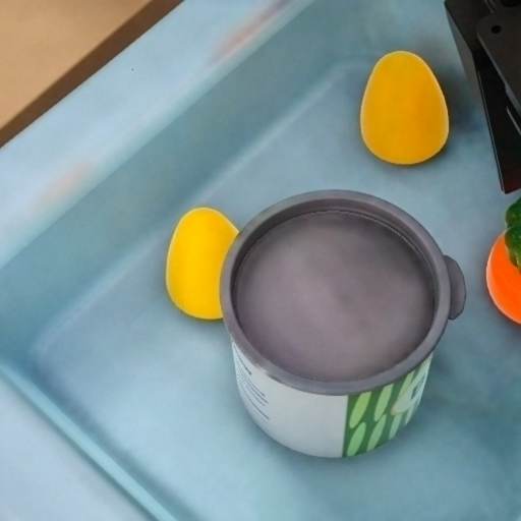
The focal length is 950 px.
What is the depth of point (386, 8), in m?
0.36
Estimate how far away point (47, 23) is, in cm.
51.2
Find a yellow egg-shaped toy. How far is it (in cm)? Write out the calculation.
Location: (395, 131)
Edges: (361, 107), (446, 107)
Apparent size = 446 − 361 = 85 px
Physical size ≈ 3.1 cm
Depth = focal length × physical size / apparent size = 950 × 3.1 / 85 = 34.6 cm
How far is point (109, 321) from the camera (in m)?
0.33
